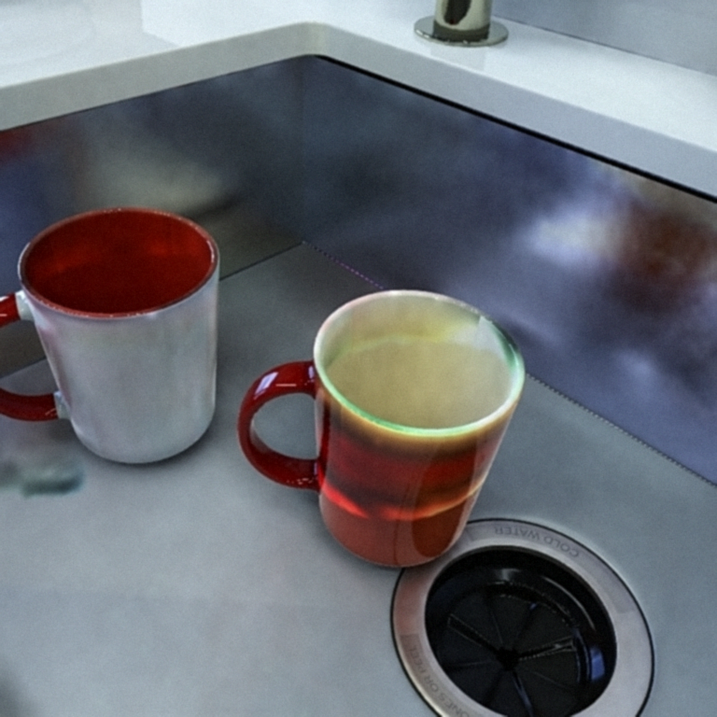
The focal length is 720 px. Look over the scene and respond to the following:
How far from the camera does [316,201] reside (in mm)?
510

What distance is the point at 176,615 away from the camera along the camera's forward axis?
1.030 ft

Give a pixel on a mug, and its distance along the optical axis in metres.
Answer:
[158, 269], 0.378 metres

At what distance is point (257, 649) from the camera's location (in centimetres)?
30.5

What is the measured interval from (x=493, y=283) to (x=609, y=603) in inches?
7.29

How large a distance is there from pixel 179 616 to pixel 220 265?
25.1cm

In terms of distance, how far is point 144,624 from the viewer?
30.9 cm

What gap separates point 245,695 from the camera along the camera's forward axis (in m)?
0.289

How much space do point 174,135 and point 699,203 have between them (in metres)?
0.283

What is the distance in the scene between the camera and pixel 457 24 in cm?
40.9

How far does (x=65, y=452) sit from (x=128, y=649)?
0.391 ft

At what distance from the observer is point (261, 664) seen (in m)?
0.300

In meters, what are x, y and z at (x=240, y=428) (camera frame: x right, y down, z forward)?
(-0.052, 0.031, 0.319)

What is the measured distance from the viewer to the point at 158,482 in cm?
36.7

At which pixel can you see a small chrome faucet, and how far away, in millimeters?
(464, 25), 409 millimeters

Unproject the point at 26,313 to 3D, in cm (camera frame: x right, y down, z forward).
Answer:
(-14.7, -2.0, 31.7)

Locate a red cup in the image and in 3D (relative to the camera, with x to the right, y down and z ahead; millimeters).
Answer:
(442, 414), at (43, 28, 362)

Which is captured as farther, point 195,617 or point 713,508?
point 713,508

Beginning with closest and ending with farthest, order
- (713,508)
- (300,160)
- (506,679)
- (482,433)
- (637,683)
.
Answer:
(482,433)
(637,683)
(506,679)
(713,508)
(300,160)

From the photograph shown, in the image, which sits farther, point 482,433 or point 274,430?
point 274,430
